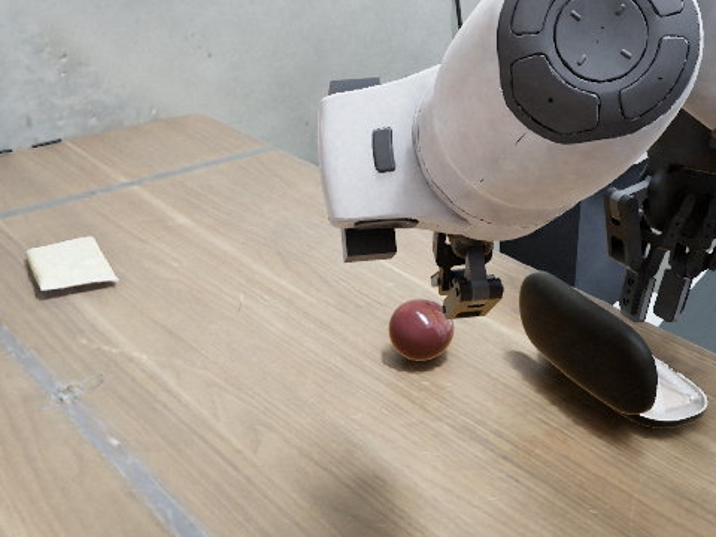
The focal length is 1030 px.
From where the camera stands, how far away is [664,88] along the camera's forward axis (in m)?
0.347

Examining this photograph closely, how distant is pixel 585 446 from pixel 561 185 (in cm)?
42.0

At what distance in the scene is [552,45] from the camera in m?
0.347

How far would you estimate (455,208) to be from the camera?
471mm

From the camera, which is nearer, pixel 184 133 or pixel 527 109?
pixel 527 109

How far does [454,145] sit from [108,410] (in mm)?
501

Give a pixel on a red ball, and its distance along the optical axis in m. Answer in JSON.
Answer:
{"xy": [413, 328], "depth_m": 0.847}

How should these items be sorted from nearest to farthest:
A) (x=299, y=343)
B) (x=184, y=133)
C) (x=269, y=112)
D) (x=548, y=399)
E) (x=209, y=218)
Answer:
(x=548, y=399) → (x=299, y=343) → (x=209, y=218) → (x=184, y=133) → (x=269, y=112)

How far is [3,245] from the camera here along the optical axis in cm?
112.4

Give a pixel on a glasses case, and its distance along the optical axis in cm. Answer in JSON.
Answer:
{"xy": [628, 370], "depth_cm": 73.7}

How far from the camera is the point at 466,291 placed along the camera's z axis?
0.569 metres

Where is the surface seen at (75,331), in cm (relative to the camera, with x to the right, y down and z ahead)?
(-25.9, 5.8, 94.0)

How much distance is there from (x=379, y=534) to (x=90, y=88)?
97.1 cm

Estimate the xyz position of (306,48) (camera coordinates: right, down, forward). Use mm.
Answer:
(-83, -353, 1644)

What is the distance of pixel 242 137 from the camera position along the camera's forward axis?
1445 millimetres

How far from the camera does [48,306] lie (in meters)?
0.988

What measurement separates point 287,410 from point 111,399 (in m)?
0.147

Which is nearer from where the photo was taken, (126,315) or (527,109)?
(527,109)

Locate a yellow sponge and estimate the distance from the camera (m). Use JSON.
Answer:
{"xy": [57, 273], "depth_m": 1.015}

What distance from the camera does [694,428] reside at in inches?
30.62
